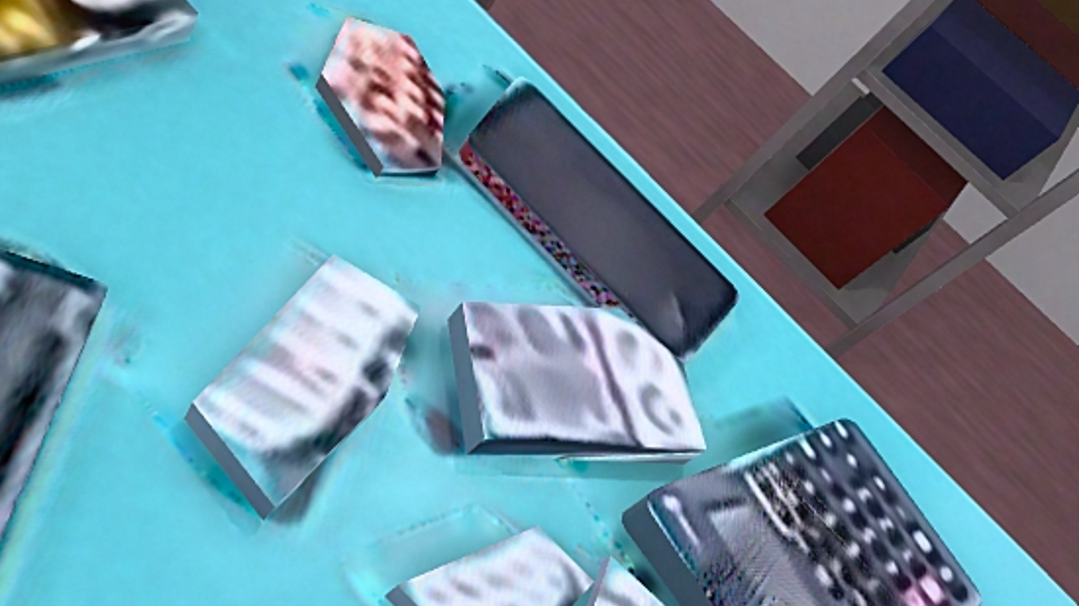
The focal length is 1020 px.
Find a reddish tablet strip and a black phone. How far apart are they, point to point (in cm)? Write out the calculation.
Reddish tablet strip: pixel (397, 122), depth ≈ 50.8 cm
Black phone: pixel (671, 303), depth ≈ 51.2 cm
Offset in the image plane ≈ 16.4 cm
Depth offset = 51.2 − 50.8 = 0.4 cm
Total distance = √(offset in the image plane² + depth offset²) = √(16.4² + 0.4²) = 16.4 cm
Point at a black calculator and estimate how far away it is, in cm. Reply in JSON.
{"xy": [748, 536], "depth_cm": 43.8}
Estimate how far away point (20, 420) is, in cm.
34.8
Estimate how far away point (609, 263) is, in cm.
51.0
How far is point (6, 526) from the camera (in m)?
0.339
